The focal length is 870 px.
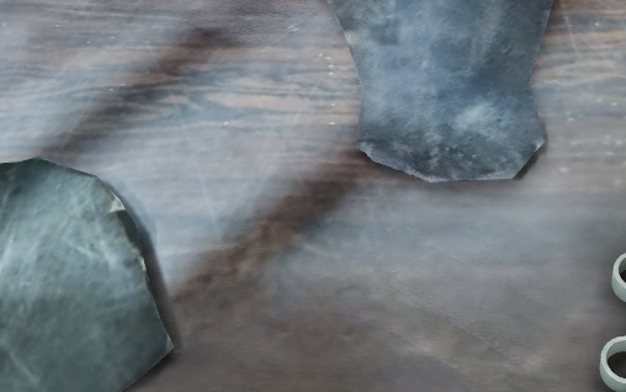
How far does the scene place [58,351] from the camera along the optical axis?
15.97 inches

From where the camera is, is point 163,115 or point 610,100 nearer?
point 610,100

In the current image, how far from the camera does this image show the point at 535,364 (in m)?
0.357

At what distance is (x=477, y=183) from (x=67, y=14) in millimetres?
302

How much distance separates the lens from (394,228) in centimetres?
41.4

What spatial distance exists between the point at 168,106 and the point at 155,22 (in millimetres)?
78

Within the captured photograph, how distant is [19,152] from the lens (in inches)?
19.52

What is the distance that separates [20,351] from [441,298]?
0.637ft

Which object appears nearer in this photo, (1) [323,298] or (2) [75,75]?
(1) [323,298]

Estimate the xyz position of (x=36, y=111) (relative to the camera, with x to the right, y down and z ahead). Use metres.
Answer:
(-0.160, -0.049, 0.515)

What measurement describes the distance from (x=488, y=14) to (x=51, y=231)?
0.874ft

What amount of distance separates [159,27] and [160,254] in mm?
175

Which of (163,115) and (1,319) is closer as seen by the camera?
(1,319)

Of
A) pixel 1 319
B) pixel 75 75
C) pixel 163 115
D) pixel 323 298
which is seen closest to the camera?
pixel 323 298

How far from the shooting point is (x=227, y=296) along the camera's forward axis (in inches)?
16.07

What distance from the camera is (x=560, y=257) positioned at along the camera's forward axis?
387 millimetres

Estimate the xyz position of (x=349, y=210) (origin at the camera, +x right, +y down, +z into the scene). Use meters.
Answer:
(0.018, 0.007, 0.426)

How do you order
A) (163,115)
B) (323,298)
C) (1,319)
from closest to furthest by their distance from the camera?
1. (323,298)
2. (1,319)
3. (163,115)

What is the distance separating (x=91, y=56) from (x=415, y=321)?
0.907ft

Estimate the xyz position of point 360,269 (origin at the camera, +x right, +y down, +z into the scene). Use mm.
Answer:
(22, 34, 403)

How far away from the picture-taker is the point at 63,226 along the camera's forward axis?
450mm

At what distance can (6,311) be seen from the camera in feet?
1.397

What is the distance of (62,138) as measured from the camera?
496mm
